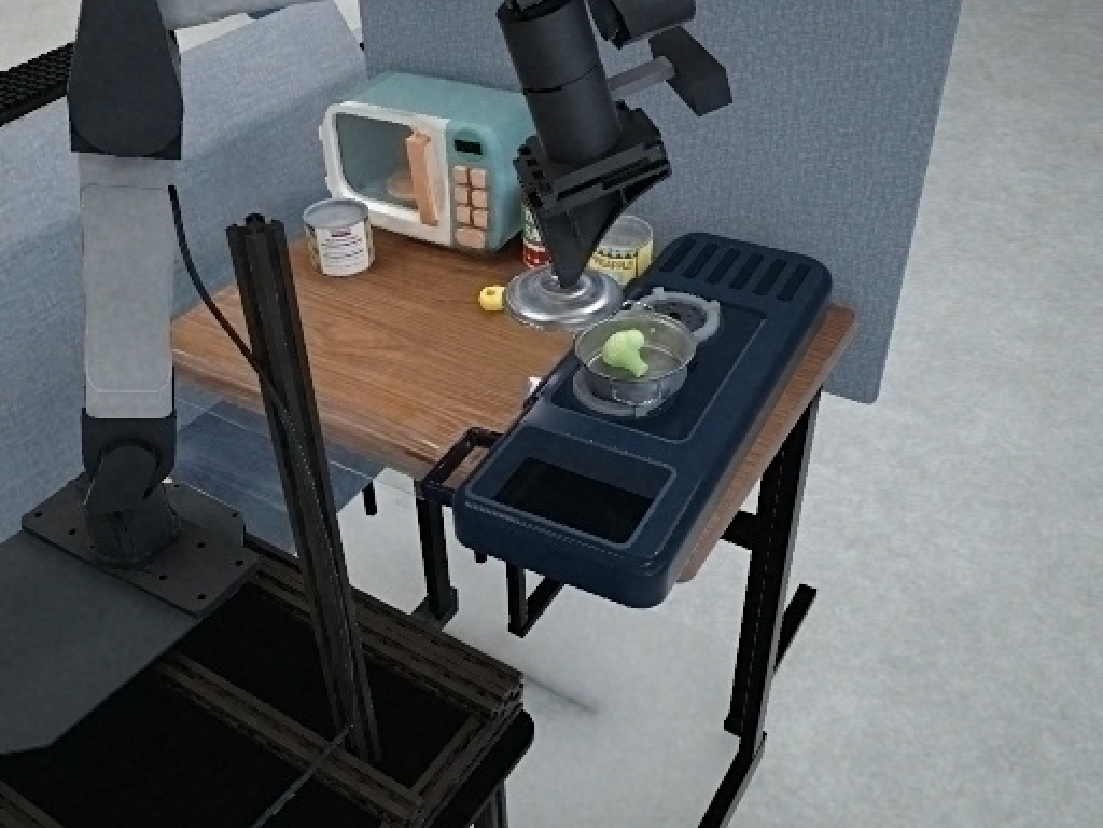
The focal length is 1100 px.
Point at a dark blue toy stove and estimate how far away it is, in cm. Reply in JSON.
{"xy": [630, 546], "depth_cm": 75.8}
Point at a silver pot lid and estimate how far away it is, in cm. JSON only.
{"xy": [522, 302], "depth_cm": 82.2}
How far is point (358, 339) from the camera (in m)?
1.04
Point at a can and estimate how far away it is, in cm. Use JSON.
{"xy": [358, 253], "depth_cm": 112.3}
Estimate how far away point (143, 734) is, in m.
0.80
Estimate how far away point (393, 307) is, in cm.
108.3
